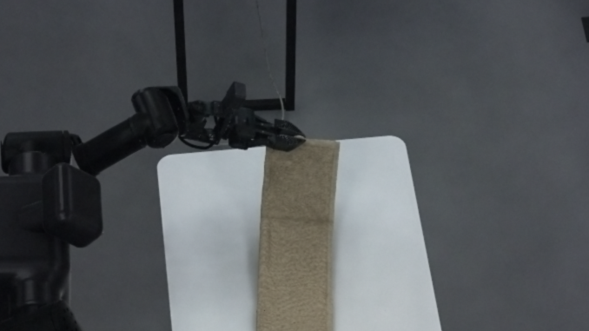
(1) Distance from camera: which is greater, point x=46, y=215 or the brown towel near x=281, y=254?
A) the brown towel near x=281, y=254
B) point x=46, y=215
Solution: A
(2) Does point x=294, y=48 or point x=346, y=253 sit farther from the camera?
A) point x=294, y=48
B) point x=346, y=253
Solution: A
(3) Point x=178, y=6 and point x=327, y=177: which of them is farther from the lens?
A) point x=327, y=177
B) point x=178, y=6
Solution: B
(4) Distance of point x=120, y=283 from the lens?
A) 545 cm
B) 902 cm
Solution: A
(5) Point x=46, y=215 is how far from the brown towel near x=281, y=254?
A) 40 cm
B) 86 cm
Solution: B
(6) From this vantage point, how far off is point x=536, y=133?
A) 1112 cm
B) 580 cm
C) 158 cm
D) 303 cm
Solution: B
